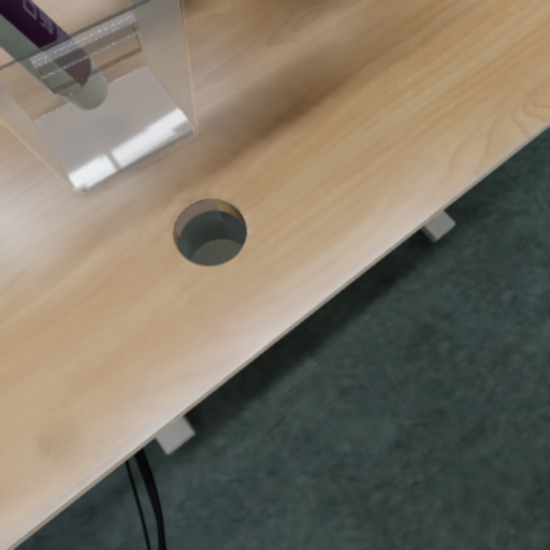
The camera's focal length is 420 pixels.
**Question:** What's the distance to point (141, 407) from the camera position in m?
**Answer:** 0.251 metres.

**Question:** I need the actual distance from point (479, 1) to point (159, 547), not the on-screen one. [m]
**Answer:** 0.879 metres.

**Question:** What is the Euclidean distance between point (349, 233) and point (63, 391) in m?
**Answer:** 0.205 metres.

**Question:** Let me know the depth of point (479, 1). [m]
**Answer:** 0.361 metres.

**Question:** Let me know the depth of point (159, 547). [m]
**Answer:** 0.734 metres.

